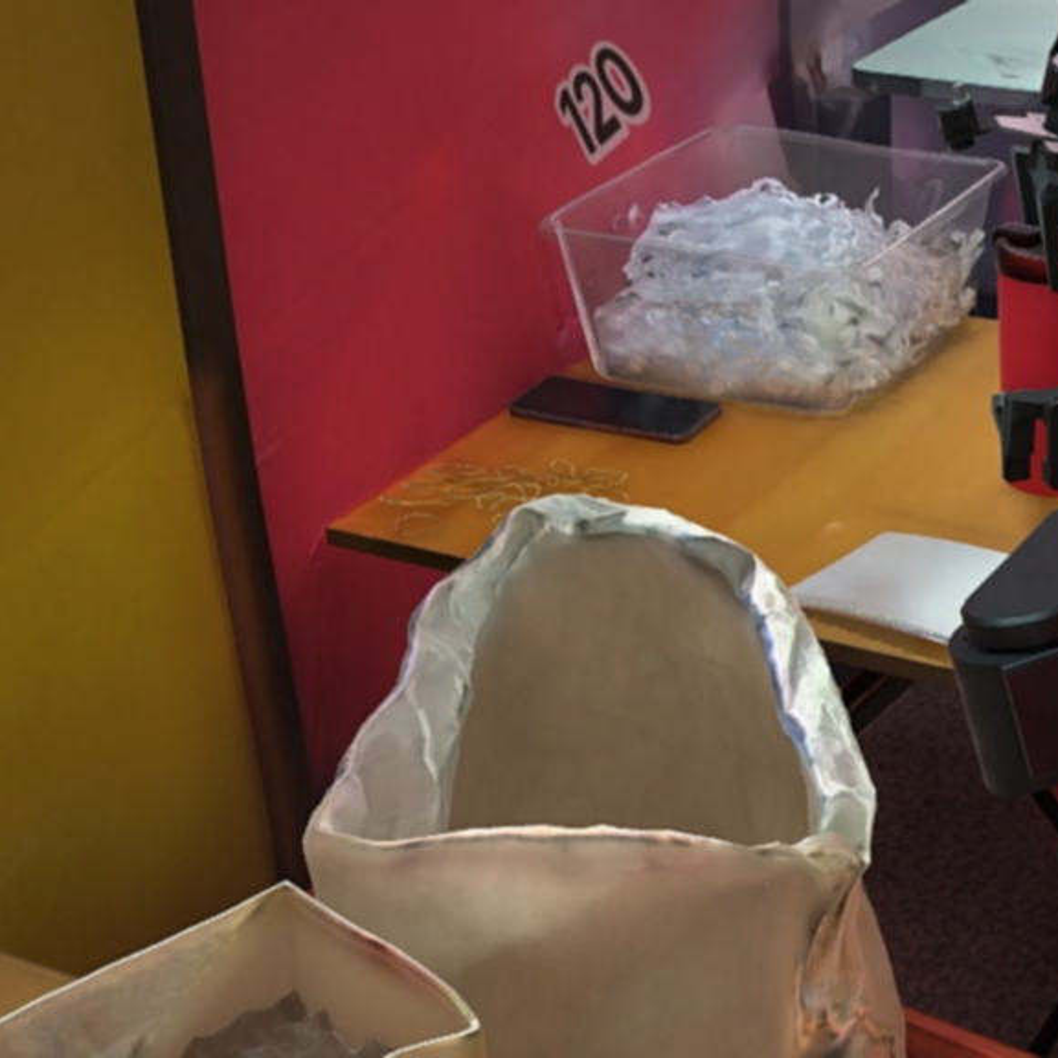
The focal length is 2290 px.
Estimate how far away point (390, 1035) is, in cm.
108.0
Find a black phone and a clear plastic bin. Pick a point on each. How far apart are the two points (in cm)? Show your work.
Black phone: pixel (687, 412), depth ≈ 185.3 cm
Clear plastic bin: pixel (770, 355), depth ≈ 183.4 cm
Offset in the image plane ≈ 8.0 cm
Depth offset = 185.3 − 183.4 = 1.9 cm
Total distance = √(offset in the image plane² + depth offset²) = √(8.0² + 1.9²) = 8.2 cm
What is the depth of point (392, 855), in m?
1.132
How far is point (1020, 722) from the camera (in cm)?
123.9
